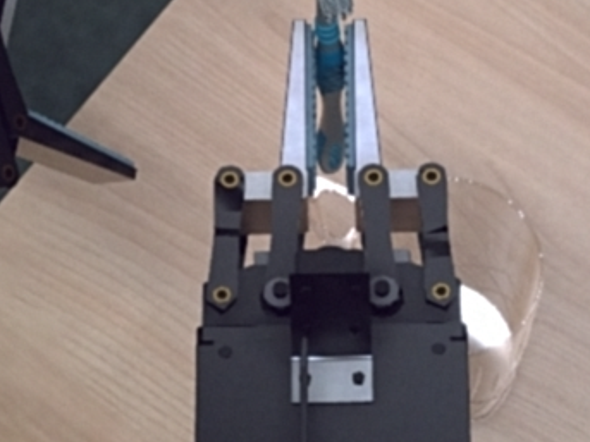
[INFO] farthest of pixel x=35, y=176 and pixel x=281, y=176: Pixel x=35, y=176
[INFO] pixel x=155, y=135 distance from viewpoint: 1.66 m
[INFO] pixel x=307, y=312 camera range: 1.32 m
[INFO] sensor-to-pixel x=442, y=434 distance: 1.32 m
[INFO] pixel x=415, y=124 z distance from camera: 1.66 m
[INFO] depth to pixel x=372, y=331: 1.34 m
